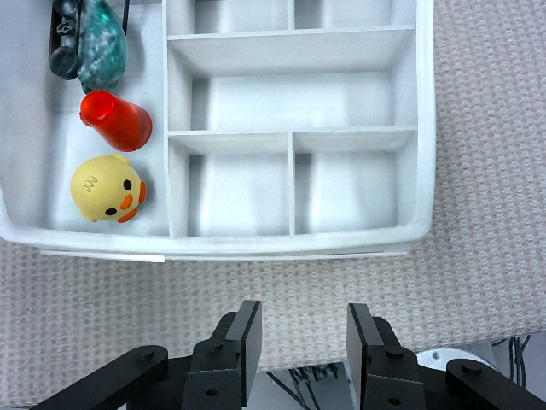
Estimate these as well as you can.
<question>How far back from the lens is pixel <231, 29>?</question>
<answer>about 23.1 centimeters</answer>
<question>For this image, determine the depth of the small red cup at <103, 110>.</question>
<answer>about 19.4 centimeters</answer>
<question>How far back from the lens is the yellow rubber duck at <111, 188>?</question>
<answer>about 19.4 centimeters</answer>
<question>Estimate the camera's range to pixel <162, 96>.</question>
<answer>about 22.9 centimeters</answer>
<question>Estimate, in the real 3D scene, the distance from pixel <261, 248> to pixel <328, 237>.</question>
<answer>about 3.2 centimeters</answer>
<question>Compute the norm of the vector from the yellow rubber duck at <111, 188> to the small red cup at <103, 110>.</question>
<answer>about 3.8 centimeters</answer>
